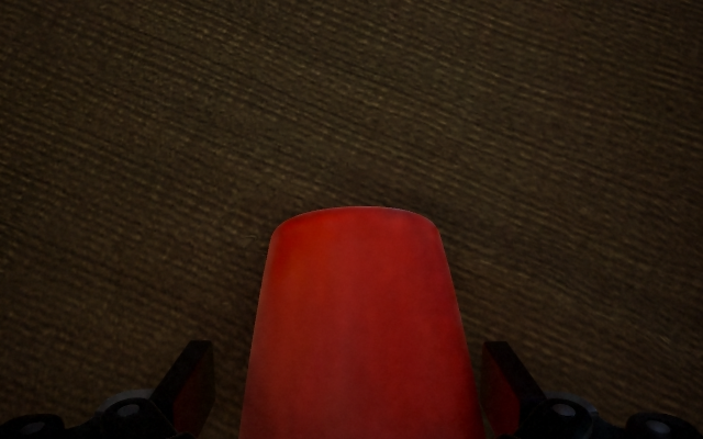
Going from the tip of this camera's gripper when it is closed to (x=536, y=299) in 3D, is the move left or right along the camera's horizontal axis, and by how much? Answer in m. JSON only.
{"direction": "right", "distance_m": 0.073}

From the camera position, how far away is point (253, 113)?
8.24 inches

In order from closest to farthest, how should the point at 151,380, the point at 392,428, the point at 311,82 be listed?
the point at 392,428 → the point at 151,380 → the point at 311,82

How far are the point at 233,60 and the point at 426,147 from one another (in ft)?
0.291

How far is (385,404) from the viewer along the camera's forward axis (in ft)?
0.406

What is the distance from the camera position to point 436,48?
0.715ft

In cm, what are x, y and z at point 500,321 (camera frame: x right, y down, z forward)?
(5.7, 3.9, 19.6)

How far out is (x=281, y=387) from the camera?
5.17 inches

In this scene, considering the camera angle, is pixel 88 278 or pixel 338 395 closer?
pixel 338 395

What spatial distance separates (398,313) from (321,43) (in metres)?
0.134

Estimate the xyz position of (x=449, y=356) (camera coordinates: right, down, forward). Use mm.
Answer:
(26, 37, 137)

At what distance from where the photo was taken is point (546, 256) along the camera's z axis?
0.657ft

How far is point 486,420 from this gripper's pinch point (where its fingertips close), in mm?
62

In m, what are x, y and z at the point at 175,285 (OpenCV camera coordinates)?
(-0.069, 0.026, 0.199)

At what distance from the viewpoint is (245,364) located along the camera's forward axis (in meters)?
0.193

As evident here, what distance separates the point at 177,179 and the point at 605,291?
6.96 inches

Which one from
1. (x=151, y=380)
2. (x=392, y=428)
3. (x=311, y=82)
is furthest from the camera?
(x=311, y=82)

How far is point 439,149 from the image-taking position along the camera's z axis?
0.687 ft

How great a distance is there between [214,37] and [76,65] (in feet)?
0.193

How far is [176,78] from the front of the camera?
8.37 inches

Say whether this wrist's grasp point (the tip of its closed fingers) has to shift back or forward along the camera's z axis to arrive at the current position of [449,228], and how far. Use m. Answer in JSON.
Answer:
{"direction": "forward", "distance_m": 0.027}

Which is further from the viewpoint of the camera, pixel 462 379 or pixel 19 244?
pixel 19 244

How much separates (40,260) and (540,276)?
0.197 m

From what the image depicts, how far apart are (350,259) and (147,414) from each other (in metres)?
0.061

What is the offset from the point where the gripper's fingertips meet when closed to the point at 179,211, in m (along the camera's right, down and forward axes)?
(-0.067, -0.049, 0.028)

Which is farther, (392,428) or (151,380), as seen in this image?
(151,380)

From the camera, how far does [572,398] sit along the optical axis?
0.129 m
